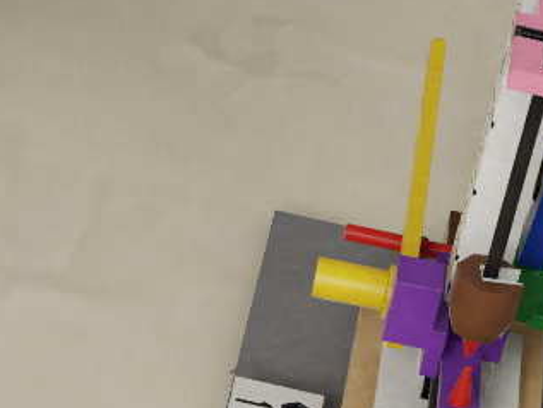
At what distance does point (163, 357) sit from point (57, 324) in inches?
1.73

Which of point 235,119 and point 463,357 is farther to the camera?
point 235,119

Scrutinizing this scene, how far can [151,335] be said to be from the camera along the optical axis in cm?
97.0

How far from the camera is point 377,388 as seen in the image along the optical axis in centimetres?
89.1

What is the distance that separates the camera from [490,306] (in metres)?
0.817

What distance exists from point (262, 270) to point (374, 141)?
140 millimetres

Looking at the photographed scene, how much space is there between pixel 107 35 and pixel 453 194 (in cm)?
18.6

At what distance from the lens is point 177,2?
119.4 centimetres

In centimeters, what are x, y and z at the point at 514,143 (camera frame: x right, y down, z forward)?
(8.3, -2.1, 84.0)

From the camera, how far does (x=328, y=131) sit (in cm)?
112.0

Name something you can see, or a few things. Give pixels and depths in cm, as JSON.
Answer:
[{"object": "bracket", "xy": [531, 81], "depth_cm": 75.2}, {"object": "bob", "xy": [477, 300], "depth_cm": 81.6}, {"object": "collar", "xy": [429, 326], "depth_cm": 85.8}]

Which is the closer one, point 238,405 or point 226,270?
point 238,405

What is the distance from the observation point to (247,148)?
1.096 meters

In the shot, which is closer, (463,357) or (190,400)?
(463,357)

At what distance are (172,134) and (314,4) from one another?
155mm

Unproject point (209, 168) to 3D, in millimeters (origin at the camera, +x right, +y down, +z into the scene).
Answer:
(-27, -15, 1076)

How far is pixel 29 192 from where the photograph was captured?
1.036 metres

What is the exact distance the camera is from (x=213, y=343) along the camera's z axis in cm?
97.2
